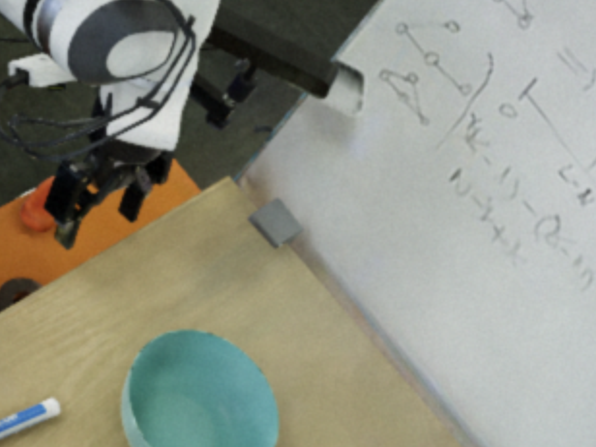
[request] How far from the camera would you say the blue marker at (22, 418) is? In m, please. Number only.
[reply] 1.26
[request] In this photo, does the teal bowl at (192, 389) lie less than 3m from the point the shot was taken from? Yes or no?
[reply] Yes.
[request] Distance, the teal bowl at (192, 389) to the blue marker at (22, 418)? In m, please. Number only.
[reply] 0.20
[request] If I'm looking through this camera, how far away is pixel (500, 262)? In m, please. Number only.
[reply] 1.46
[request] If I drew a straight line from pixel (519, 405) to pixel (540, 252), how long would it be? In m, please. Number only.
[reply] 0.21
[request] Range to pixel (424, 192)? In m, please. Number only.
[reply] 1.48
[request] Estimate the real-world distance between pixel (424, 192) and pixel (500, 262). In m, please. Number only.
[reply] 0.12
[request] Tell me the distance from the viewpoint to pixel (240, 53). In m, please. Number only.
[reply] 1.39
